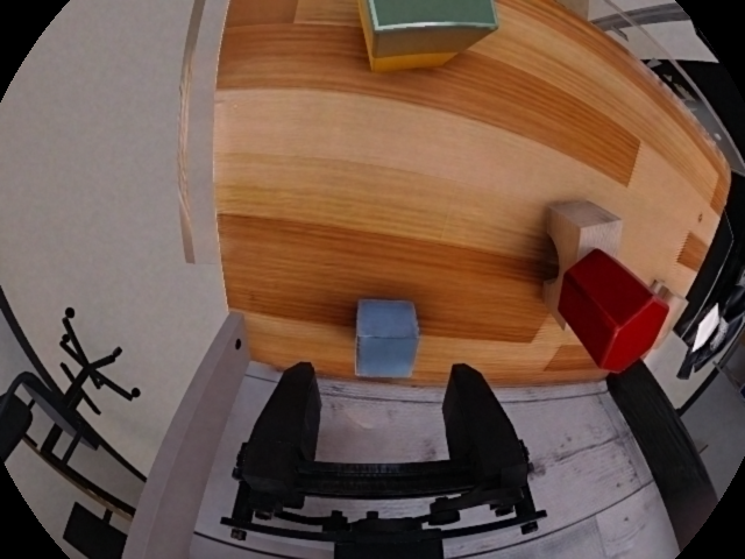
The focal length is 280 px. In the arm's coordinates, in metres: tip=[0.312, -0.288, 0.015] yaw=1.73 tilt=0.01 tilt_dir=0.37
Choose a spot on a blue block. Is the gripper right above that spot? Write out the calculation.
Blue block: pixel (401, 335)
Going straight down, the gripper lands at: (381, 348)
Gap right in the image: about 0.009 m
Gap up in the image: about 0.007 m
Image right, in the arm's axes = (cos(yaw), sin(yaw)) = (cos(1.73), sin(1.73)) = (-0.159, 0.987)
Image up, in the arm's axes = (-sin(yaw), cos(yaw)) = (-0.987, -0.159)
Move = gap right * image right + gap up * image up = 0.009 * (-0.159, 0.987) + 0.007 * (-0.987, -0.159) = (-0.008, 0.008) m
Target = tip + move = (0.312, -0.288) + (-0.008, 0.008) = (0.304, -0.280) m
Distance to move = sqrt((-0.008)^2 + 0.008^2) = 0.011 m
Lined up (within 0.02 m)? 0.011 < 0.02, so yes
